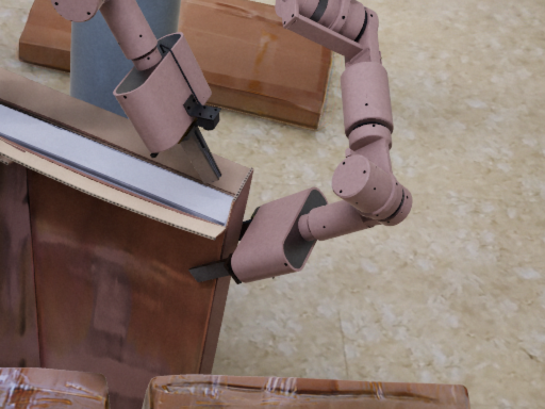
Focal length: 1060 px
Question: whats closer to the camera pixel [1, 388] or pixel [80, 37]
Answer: pixel [1, 388]

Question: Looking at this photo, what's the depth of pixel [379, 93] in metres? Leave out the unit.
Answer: 1.42

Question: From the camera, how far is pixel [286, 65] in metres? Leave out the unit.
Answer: 2.72

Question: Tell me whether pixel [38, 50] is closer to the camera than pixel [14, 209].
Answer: no

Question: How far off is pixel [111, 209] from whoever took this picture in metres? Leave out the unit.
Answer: 1.54

